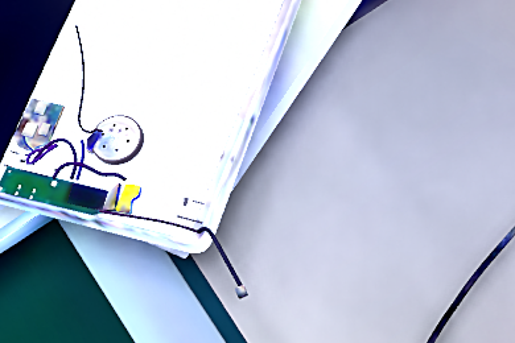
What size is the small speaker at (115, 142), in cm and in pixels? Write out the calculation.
Real span ≈ 2.6 cm
Edge pixels: (102, 162), (132, 118)
Apparent span = √((132 - 102)² + (162 - 118)²) = 53 px
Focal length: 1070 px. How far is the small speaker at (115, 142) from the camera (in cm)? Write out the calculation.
Distance = focal length · real span / apparent span = 1070 · 2.6 / 53 = 52.5 cm
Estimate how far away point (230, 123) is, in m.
0.524
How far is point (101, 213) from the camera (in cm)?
51.3
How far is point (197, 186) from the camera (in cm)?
51.4
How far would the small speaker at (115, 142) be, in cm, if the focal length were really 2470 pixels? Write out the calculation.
Distance = focal length · real span / apparent span = 2470 · 2.6 / 53 = 121.2 cm
